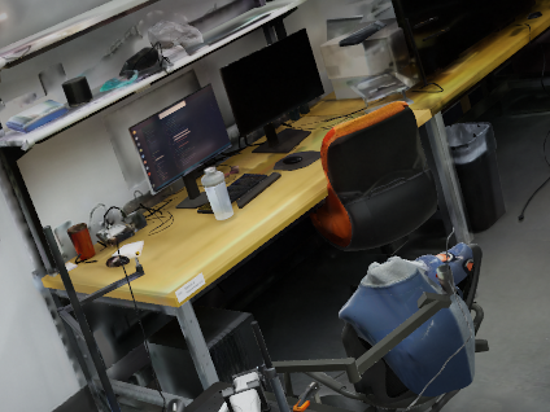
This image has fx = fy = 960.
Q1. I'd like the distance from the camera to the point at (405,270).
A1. 262 centimetres.

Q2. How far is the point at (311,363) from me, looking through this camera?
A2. 219 centimetres.

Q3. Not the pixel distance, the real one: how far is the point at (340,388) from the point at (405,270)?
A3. 46 centimetres.

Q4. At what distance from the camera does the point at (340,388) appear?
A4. 285 centimetres.

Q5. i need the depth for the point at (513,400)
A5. 370 centimetres.

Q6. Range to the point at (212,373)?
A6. 371 centimetres.

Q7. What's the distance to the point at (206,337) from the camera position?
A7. 388 centimetres.

